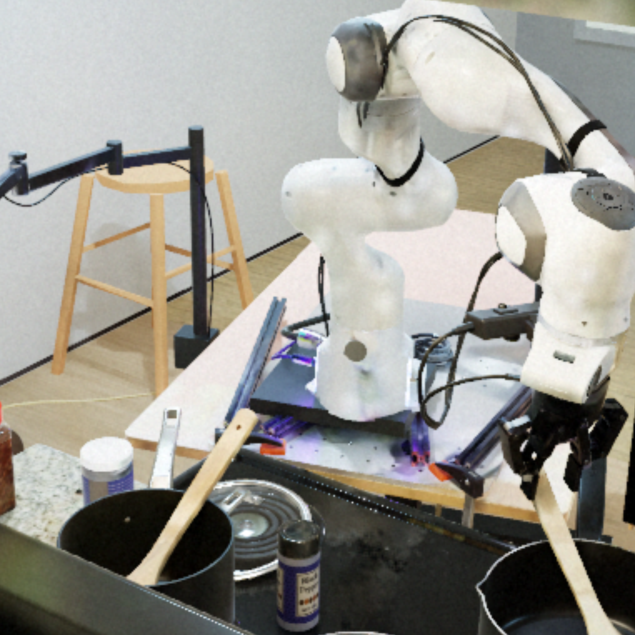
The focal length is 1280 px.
Query: Pick the farther one: pixel 197,234 or pixel 72,500.
A) pixel 72,500
B) pixel 197,234
Result: B
Query: Pick the farther one: the small jar at 294,614 or pixel 2,620.
A) the small jar at 294,614
B) pixel 2,620
Result: A
Query: Pick the farther one: pixel 530,75 or pixel 572,387.
A) pixel 572,387
B) pixel 530,75
Result: B
Query: If I'm looking through this camera, how far away is the wooden utensil at 172,535?
A) 1.34 meters
B) 0.66 meters
Result: A
Query: Length of the straight line joining the small jar at 294,614 and the wooden utensil at 172,535?
A) 0.30 meters
B) 0.15 meters
C) 0.11 meters
D) 0.21 meters
Result: B
Query: Can you measure pixel 72,500 to pixel 515,60?
A) 1.52 meters
B) 0.81 meters
Result: B
Query: How far is pixel 515,60 from me, looking through this camera?
A) 2.74 meters
B) 1.35 meters
Result: B
